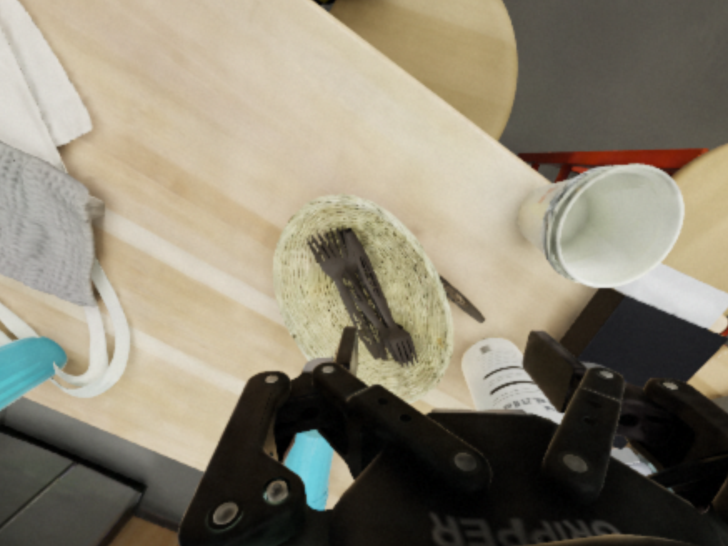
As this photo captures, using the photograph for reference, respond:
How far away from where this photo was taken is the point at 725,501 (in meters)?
0.056

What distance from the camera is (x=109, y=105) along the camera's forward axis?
33.8cm

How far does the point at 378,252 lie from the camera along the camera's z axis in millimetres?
338

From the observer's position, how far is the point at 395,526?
0.176ft

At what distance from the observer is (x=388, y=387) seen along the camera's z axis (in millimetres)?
348

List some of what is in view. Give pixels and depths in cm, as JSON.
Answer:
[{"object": "paper cup", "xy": [640, 212], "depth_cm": 22.4}]

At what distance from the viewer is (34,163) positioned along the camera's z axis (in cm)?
33.4

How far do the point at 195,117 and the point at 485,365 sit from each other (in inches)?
14.59

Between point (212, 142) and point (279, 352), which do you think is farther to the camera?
point (279, 352)

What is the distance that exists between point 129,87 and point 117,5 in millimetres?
57

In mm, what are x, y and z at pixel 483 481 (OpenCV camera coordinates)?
(26, 45, 57)

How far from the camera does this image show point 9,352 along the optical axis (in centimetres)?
37.3

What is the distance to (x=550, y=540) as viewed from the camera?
5.0 centimetres

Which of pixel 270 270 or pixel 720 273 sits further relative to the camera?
pixel 720 273

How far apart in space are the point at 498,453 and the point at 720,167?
64.5 cm

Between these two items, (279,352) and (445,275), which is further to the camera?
(279,352)

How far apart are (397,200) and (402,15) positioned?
0.942 feet

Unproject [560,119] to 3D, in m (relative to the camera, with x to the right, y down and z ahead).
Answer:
(0.698, -0.512, 1.140)
